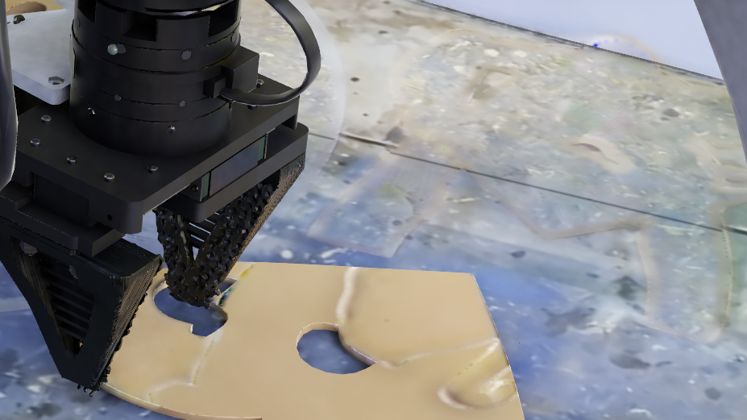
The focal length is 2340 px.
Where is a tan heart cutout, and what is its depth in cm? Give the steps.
Pixel: (407, 384)
Endpoints: (103, 389), (522, 412)
Size in pixels = √((522 - 103)² + (412 - 389)²) = 420 px
Physical size ≈ 15.8 cm
Distance = focal length · physical size / size in pixels = 2340 · 15.8 / 420 = 88.0 cm
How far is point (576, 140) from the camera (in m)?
1.057
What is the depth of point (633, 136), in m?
1.066
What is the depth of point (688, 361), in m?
0.927
